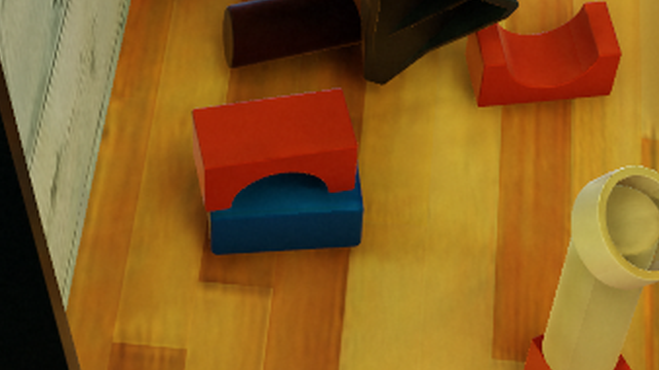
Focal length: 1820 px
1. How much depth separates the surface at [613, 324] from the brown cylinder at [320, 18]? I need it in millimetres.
141 millimetres
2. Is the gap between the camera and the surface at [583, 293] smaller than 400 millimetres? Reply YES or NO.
NO
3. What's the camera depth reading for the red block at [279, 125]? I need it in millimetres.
707 millimetres
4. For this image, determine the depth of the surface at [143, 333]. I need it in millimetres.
719 millimetres
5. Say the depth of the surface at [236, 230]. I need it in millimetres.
726 millimetres
